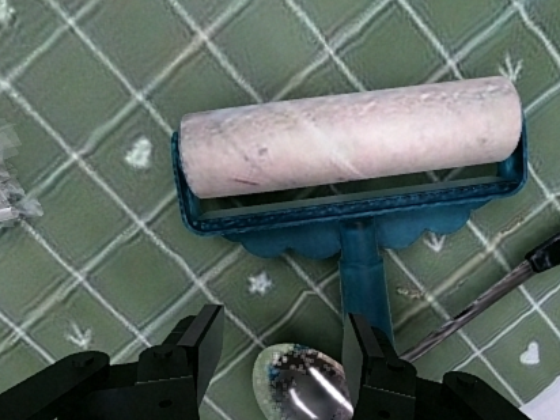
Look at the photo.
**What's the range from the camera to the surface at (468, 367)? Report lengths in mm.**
Roughly 231 millimetres.

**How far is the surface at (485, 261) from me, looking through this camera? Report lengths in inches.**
Roughly 8.7 inches.

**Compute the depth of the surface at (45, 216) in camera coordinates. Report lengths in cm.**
Roughly 23.1 centimetres.

